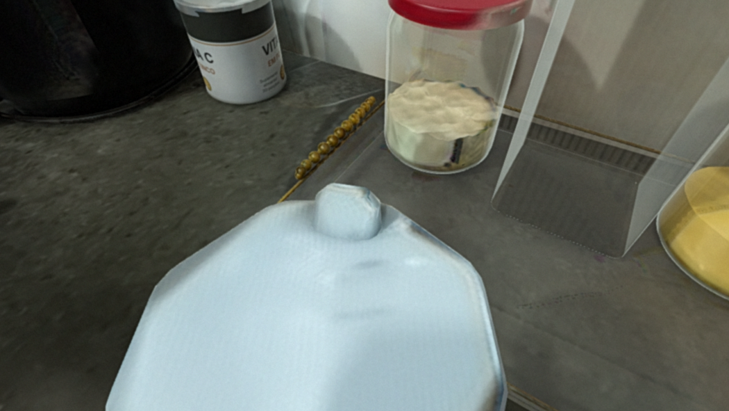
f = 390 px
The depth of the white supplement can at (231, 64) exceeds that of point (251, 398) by 31.3 centimetres.
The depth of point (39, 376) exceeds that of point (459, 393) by 15.9 centimetres.
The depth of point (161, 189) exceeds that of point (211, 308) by 25.1 centimetres.
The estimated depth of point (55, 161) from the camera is 37.0 centimetres.
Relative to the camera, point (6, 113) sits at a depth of 41.3 centimetres.
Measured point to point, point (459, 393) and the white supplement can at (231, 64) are 39.4 centimetres apart.
